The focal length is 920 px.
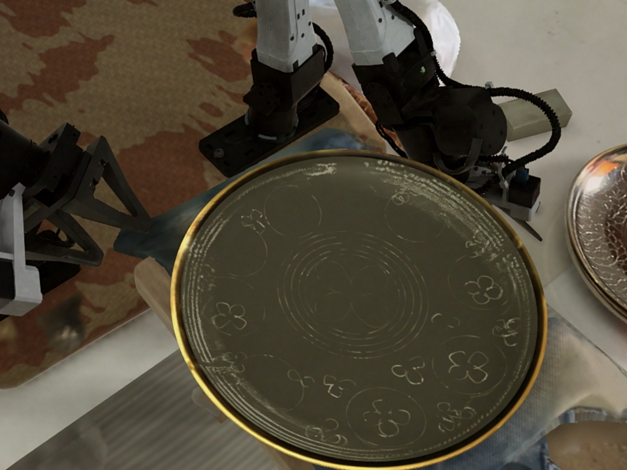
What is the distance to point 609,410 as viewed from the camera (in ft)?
2.59

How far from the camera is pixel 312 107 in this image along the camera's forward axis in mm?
1268

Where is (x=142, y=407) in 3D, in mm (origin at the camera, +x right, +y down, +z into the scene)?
(-197, 198, 1068)

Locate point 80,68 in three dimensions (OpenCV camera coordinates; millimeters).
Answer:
(-324, -232, 1291)

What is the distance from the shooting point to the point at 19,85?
126.2 centimetres

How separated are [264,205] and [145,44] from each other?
0.54 m

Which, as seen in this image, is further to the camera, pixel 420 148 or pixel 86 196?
pixel 420 148

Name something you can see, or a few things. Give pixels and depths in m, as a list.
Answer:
- large gold rimmed tray [335, 292]: 0.848 m

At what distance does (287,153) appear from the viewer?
0.98 meters

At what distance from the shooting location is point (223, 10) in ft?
4.54

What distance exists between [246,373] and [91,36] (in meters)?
0.73

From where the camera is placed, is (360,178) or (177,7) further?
(177,7)

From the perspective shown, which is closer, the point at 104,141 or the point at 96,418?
the point at 104,141

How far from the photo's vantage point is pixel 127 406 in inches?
42.00

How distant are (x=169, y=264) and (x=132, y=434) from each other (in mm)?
262

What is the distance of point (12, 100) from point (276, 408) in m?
0.69

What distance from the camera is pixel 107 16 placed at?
135.5 cm

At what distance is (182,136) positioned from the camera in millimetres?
1237
